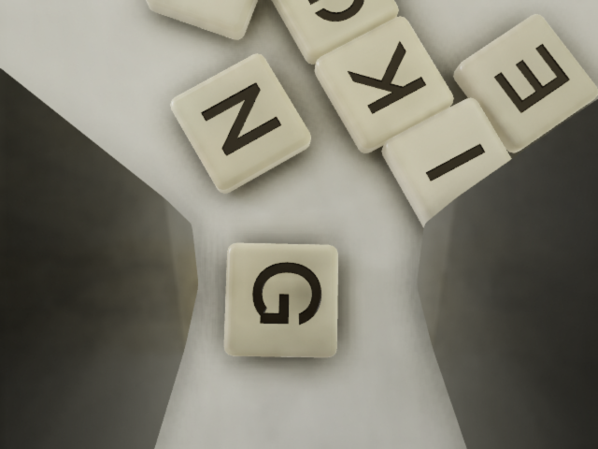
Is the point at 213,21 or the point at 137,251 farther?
the point at 213,21

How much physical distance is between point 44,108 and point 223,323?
0.071m

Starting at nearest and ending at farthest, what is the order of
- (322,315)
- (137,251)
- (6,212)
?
(6,212), (137,251), (322,315)

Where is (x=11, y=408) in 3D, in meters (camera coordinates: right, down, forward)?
(-0.018, 0.011, 0.039)

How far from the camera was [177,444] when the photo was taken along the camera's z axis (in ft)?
0.345

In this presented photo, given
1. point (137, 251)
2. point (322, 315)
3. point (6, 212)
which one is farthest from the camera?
point (322, 315)

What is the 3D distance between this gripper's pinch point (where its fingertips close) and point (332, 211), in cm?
1.9

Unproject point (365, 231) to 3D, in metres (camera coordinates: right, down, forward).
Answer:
(0.012, 0.001, 0.111)

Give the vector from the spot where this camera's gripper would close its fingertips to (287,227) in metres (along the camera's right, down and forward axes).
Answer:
(-0.003, -0.003, 0.016)

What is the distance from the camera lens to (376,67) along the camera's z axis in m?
0.110

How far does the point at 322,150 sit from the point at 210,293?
3.2cm

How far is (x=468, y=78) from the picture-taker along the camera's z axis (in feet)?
0.361

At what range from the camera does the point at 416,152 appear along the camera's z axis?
10.8 centimetres

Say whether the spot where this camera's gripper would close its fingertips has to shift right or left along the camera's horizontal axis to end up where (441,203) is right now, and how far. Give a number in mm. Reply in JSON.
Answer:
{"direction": "right", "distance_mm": 23}

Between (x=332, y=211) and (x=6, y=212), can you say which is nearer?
(x=6, y=212)

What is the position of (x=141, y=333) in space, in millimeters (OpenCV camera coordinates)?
(-17, 11, 65)

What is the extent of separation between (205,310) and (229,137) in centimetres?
3.0

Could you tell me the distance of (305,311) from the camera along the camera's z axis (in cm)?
10.4

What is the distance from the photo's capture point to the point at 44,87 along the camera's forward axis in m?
0.113

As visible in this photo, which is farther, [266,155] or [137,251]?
[266,155]

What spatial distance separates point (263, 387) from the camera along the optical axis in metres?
0.107

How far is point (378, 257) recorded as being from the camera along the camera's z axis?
0.362 feet

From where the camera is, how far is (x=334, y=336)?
0.339ft

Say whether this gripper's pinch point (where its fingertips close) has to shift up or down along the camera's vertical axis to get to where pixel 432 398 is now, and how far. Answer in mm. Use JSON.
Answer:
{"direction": "down", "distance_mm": 26}

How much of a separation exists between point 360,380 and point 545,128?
5.4 centimetres

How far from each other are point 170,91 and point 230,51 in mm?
13

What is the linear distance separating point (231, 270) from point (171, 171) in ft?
0.072
